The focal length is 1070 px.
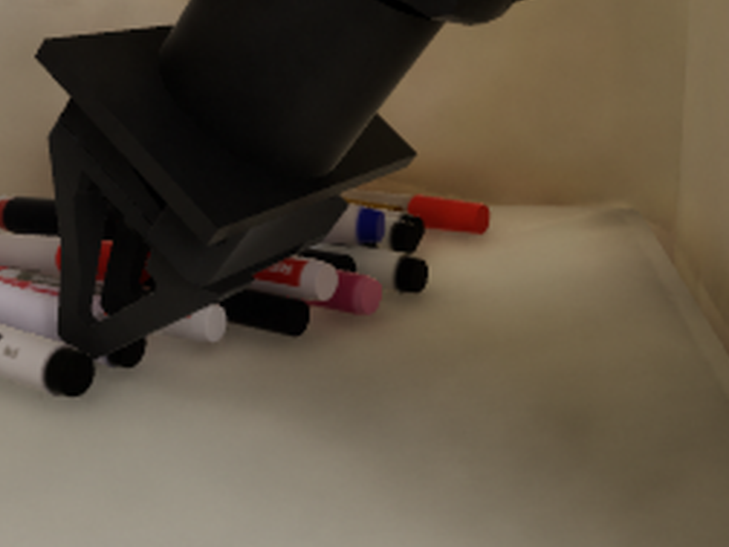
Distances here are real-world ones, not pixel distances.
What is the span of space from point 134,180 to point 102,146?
0.013 m

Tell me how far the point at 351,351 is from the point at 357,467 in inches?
3.38

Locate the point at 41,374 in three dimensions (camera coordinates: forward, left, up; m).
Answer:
(0.310, 0.095, -0.030)

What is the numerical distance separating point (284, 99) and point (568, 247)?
255mm

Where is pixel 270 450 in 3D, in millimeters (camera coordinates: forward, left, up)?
(282, 25, -46)

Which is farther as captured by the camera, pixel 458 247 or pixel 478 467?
pixel 458 247

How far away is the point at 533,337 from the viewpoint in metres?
0.367

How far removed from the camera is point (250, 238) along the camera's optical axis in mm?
267

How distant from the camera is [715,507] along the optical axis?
25.2cm

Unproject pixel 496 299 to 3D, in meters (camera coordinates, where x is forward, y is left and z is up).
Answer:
(0.409, -0.049, -0.010)

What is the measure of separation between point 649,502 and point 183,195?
0.424 ft

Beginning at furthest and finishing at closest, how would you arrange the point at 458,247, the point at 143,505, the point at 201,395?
the point at 458,247, the point at 201,395, the point at 143,505

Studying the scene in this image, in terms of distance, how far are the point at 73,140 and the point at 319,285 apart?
0.359ft

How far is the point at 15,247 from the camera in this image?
398 mm

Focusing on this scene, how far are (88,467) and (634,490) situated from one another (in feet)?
0.444

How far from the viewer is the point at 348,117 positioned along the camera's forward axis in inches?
10.45

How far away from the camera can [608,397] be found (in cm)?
31.5

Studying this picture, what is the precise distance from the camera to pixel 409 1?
239 millimetres

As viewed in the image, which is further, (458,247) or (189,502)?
(458,247)

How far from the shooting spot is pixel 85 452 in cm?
28.0

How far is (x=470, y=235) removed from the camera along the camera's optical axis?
50.7 cm

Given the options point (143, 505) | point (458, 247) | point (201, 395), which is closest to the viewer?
point (143, 505)
